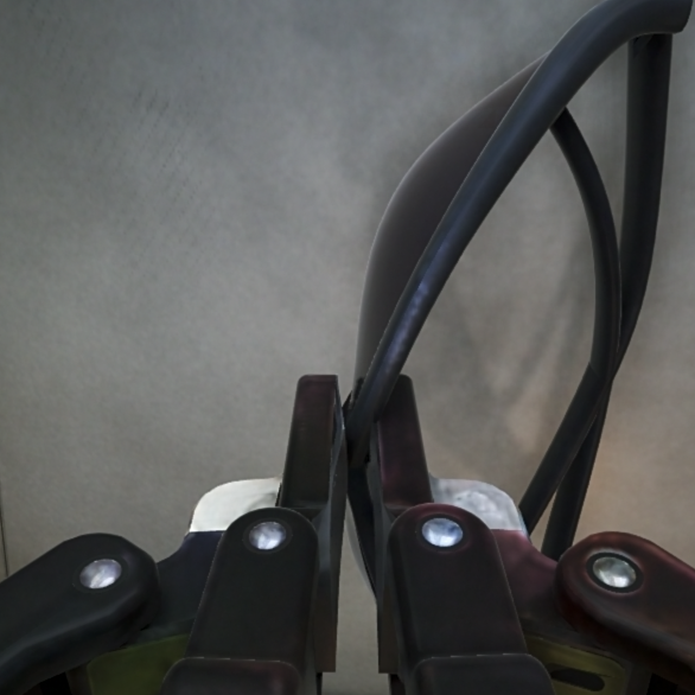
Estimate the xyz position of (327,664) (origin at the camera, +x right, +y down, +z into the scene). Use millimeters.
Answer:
(-2, 40, 98)

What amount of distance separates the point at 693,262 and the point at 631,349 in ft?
0.074

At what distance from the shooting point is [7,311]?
0.679ft

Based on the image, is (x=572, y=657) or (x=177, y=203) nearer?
(x=572, y=657)

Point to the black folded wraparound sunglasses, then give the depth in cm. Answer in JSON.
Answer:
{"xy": [515, 112], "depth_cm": 10.2}

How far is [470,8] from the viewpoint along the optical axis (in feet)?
0.474

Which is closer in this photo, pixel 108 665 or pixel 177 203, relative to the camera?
pixel 108 665

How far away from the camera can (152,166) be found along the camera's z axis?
176mm

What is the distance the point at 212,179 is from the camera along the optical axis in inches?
6.85

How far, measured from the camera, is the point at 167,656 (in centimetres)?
8.7

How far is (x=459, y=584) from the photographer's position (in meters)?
0.083

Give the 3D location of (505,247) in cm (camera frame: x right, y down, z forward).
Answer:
(3.3, -2.1, 16.4)

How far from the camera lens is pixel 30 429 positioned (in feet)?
0.740

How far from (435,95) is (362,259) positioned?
1.54 inches

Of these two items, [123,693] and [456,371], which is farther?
[456,371]

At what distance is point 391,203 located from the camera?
0.416ft

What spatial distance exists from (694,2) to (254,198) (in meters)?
0.094

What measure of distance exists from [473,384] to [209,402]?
0.070m
